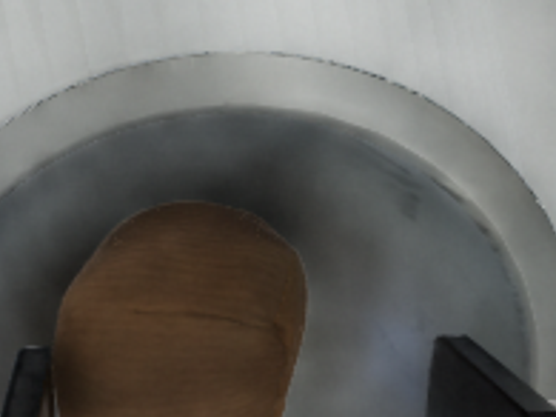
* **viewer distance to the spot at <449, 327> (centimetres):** 19.6
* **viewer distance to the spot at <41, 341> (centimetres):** 19.9
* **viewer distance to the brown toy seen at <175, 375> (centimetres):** 14.3
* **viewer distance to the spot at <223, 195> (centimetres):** 20.5
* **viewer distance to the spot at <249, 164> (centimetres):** 19.2
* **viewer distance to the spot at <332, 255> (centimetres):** 21.2
